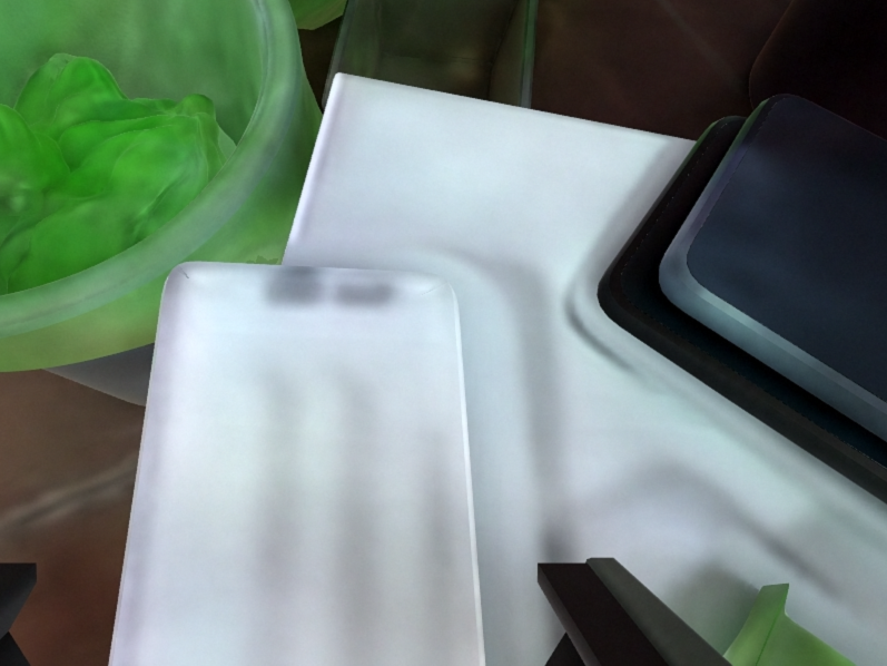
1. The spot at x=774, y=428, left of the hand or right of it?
right
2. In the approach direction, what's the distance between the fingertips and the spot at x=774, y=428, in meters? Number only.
0.04
